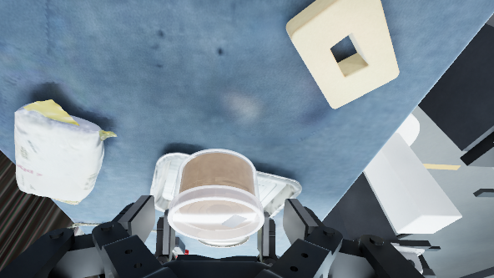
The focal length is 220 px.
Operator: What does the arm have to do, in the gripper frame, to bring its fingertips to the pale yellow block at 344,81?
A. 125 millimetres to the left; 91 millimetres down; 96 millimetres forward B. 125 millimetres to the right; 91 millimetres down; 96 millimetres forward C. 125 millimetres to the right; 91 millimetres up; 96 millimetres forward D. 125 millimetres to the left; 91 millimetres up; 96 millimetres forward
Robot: C.
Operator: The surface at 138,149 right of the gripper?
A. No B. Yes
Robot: A.
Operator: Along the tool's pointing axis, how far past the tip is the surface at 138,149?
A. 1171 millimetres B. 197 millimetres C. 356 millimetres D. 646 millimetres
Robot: B.
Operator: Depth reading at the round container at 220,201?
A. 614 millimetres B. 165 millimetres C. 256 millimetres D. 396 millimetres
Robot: B.
